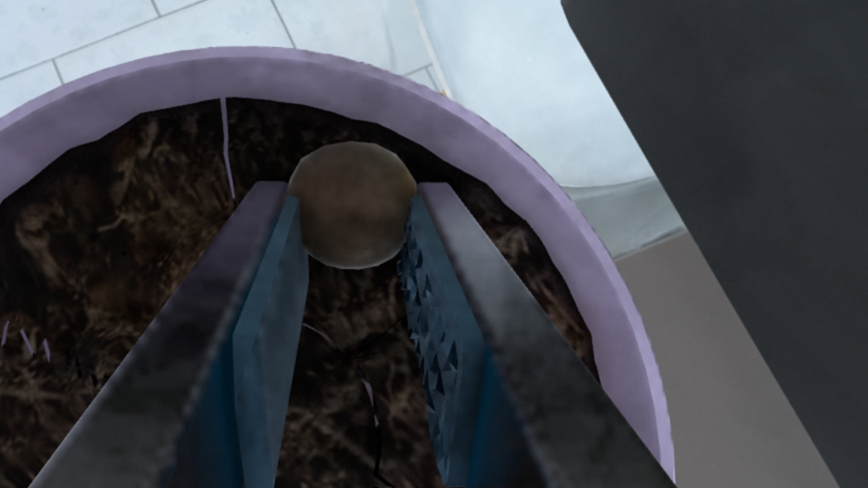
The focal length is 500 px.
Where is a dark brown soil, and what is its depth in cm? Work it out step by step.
Pixel: (100, 243)
Edge pixels: (15, 335), (189, 104)
Apparent size = √((189 − 15)² + (335 − 104)²) = 289 px
Actual size ≈ 6.3 cm
Distance from the camera = focal length × actual size ÷ apparent size = 500 × 6.3 ÷ 289 = 10.9 cm
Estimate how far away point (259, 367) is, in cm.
4.5
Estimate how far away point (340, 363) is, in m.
0.11
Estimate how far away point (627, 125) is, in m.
0.18
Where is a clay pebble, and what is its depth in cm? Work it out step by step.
Pixel: (358, 185)
Edge pixels: (335, 266), (363, 142)
Apparent size = √((363 − 335)² + (266 − 142)²) = 127 px
Actual size ≈ 2.1 cm
Distance from the camera = focal length × actual size ÷ apparent size = 500 × 2.1 ÷ 127 = 8.3 cm
